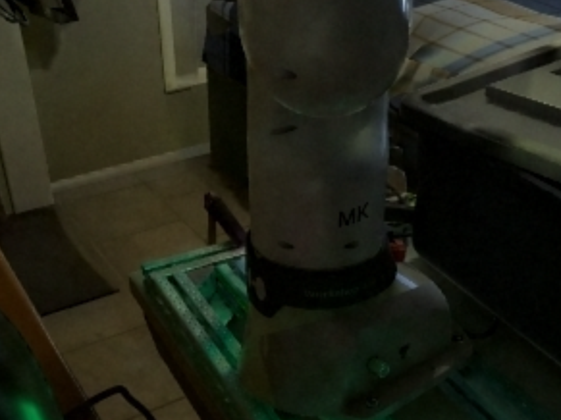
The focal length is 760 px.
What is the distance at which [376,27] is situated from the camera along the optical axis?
1.432 feet

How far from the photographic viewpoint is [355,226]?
58.2 centimetres

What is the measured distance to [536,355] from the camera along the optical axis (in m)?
0.79

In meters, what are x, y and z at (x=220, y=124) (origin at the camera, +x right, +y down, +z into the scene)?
(-0.216, -0.300, 2.750)

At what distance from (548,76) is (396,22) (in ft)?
1.65

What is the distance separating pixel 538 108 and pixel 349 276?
344 millimetres

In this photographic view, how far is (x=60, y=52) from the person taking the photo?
8.330 feet

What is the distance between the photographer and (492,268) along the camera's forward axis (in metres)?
0.80

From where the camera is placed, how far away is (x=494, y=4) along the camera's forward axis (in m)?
2.02

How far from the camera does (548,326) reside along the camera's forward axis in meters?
0.74

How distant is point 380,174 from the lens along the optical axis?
582 mm

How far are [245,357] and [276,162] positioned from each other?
201 millimetres

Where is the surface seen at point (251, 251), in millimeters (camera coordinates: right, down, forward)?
(-24, 35, 624)

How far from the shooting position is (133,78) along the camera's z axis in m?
2.72

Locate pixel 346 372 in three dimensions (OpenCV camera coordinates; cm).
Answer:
(5.4, 13.5, 62.0)

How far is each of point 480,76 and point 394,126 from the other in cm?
97.7
